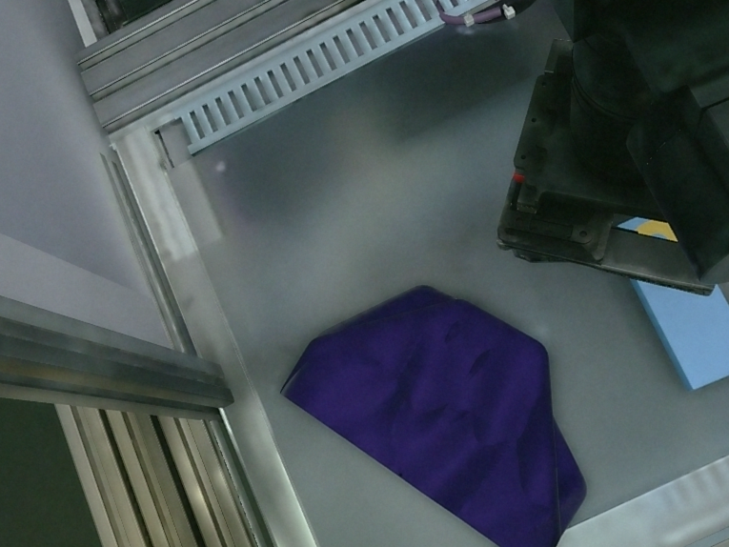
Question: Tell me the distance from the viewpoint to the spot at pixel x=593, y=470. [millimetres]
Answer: 494 millimetres

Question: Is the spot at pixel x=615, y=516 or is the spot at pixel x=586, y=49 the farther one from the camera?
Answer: The spot at pixel x=615, y=516

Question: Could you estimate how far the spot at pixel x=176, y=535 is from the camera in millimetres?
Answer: 545 millimetres

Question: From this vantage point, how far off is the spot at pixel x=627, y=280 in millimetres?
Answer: 514 millimetres

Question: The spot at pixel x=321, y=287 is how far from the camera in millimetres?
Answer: 551 millimetres

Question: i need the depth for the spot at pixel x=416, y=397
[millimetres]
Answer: 515 millimetres

